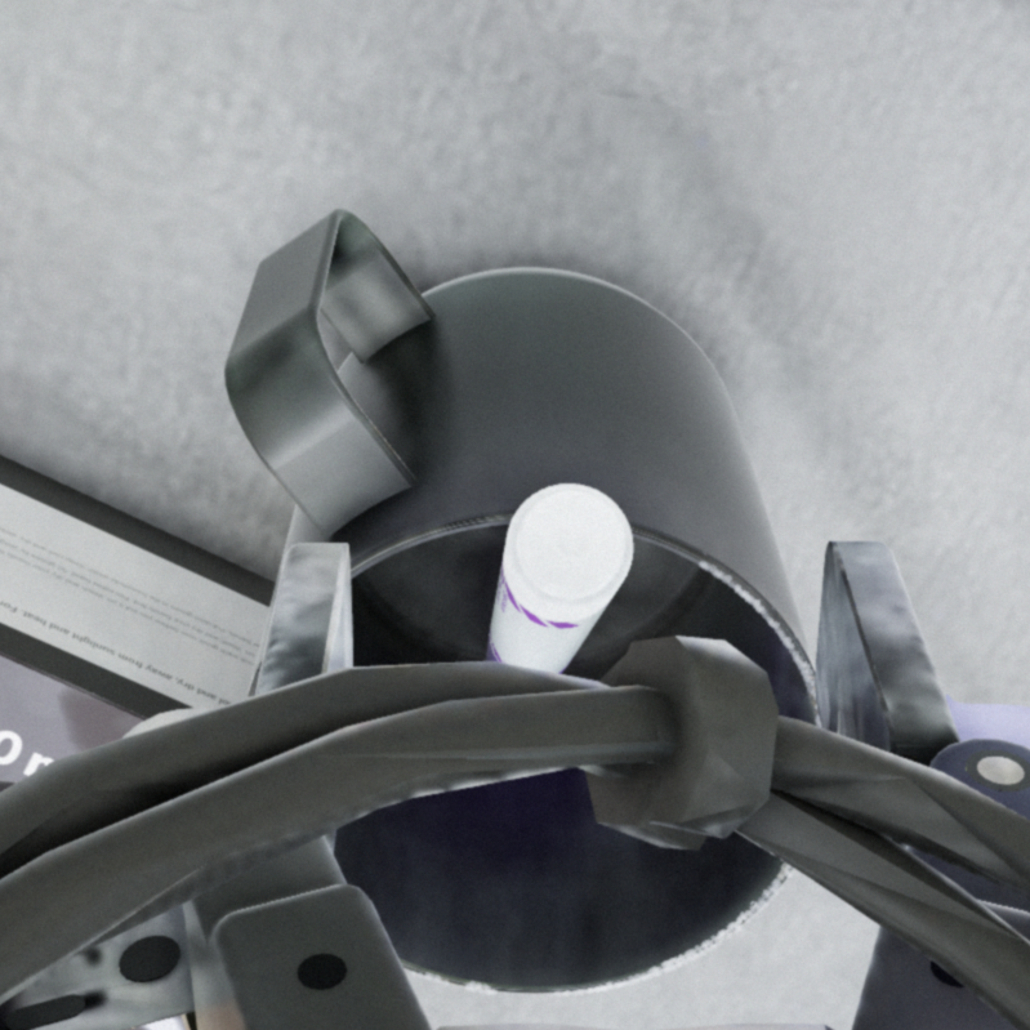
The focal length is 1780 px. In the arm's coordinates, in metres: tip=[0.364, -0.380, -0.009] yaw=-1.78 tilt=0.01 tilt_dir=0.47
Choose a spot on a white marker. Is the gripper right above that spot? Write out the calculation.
White marker: pixel (539, 624)
Where the gripper would land: (575, 520)
Error right in the picture ≈ -0.004 m
Error up in the picture ≈ -0.008 m
Picture right, in the arm's axes = (cos(yaw), sin(yaw)) = (cos(-1.78), sin(-1.78)) = (-0.208, -0.978)
Picture up, in the arm's axes = (-sin(yaw), cos(yaw)) = (0.978, -0.208)
Move = error right × picture right + error up × picture up = -0.004 × (-0.208, -0.978) + (-0.008) × (0.978, -0.208) = (-0.007, 0.006) m
Goal = tip + move = (0.364, -0.380) + (-0.007, 0.006) = (0.357, -0.374) m
Length of the move = √((-0.007)² + 0.006²) = 0.009 m
Lined up (within 0.02 m)? 0.009 < 0.02, so yes
